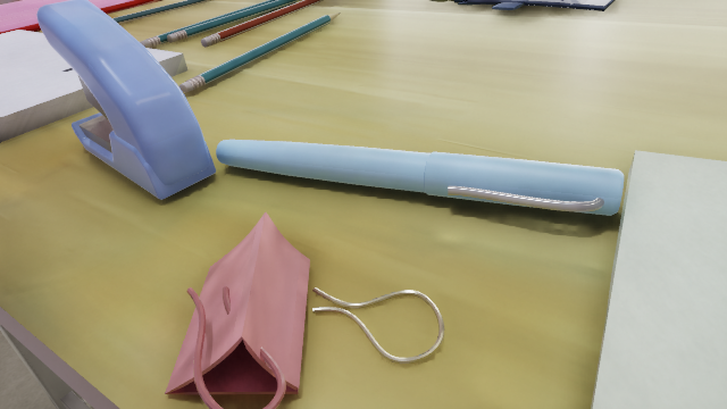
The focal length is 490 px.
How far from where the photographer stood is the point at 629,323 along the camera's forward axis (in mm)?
107

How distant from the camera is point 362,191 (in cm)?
17.6

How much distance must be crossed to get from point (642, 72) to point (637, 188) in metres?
0.13

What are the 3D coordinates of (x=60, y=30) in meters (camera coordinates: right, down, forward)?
(-0.112, -0.064, 0.180)

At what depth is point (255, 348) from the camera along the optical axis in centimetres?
9.7

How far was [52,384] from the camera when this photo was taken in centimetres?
78.0

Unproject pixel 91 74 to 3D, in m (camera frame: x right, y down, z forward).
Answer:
(-0.097, -0.046, 0.174)

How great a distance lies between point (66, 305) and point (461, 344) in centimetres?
11.1

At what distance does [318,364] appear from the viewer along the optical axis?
11.3 centimetres

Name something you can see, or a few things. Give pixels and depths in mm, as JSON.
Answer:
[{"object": "teal pencil", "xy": [291, 38], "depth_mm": 355}, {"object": "light blue pen", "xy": [535, 182], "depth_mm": 147}, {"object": "light blue stapler", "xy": [142, 91], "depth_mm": 171}]

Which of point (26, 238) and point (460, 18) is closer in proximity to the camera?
point (26, 238)

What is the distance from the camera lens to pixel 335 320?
12.4 cm

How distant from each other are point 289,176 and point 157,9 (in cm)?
40.8

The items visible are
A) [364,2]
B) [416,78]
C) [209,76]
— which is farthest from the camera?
[364,2]

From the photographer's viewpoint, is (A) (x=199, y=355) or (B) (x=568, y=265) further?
(B) (x=568, y=265)

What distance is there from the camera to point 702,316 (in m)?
0.11

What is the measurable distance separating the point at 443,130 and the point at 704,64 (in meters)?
0.15

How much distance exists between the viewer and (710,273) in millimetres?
117
